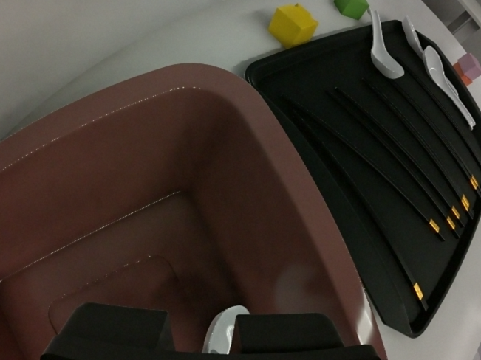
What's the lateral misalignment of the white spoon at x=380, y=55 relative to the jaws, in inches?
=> right by 8.3 inches
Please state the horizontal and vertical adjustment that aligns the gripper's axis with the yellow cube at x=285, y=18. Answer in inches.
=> right by 2.7 inches; up by 9.3 inches
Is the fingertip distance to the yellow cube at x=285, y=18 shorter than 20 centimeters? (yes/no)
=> no
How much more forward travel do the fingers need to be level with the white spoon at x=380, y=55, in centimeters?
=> approximately 19.5 centimeters
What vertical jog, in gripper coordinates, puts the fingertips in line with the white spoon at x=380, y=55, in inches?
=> up by 9.2 inches
